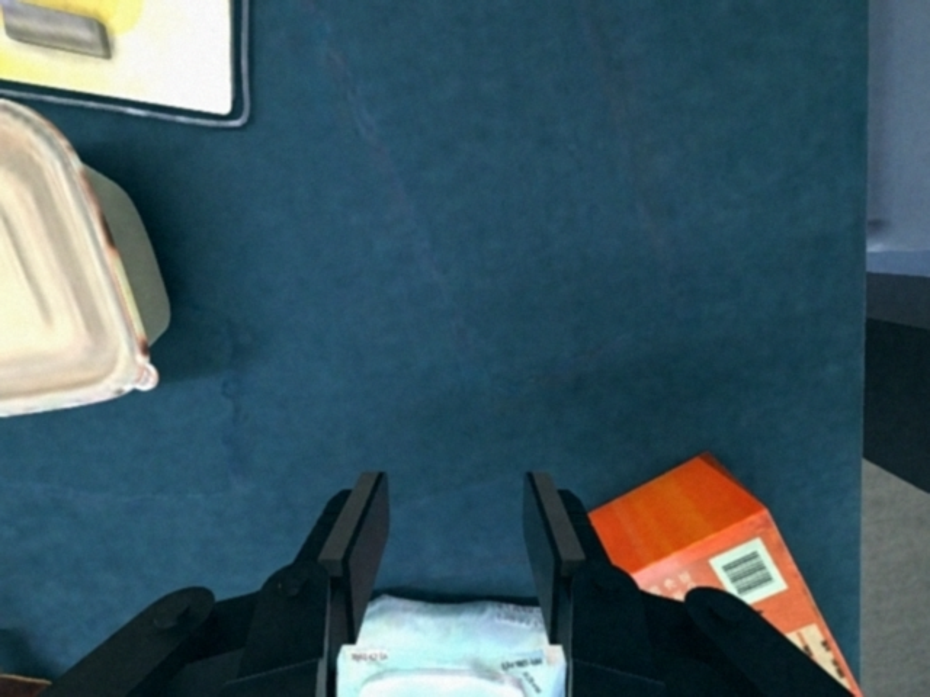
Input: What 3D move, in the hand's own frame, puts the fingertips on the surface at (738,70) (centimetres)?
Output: right: 13.9, up: 16.2, forward: 12.1
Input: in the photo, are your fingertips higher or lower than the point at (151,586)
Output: higher
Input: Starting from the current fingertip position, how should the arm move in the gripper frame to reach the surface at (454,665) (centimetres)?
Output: left: 0.4, down: 19.0, forward: 10.2
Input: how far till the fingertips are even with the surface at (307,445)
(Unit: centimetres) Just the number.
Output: 12.8
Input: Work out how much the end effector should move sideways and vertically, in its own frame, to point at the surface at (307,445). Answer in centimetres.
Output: left: 9.8, down: 4.5
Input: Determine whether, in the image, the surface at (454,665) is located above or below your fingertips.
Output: below
